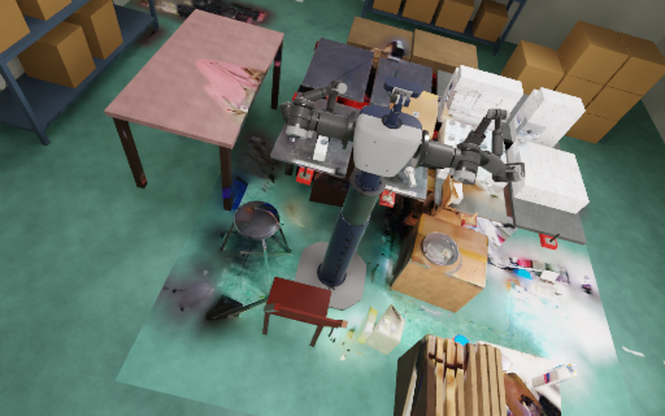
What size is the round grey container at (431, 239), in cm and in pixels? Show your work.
Physical span: about 22.3 cm
Edge pixels: (423, 249), (458, 249)
Span in the image = 458 - 423 = 35 px
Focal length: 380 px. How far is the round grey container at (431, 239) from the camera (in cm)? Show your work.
Depth = focal length * physical span / span in the image = 380 * 22.3 / 35 = 242.1 cm
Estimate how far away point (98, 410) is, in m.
2.023
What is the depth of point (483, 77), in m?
2.435
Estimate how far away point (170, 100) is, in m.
2.444
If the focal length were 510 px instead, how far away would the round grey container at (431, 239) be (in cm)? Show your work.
Depth = focal length * physical span / span in the image = 510 * 22.3 / 35 = 324.9 cm
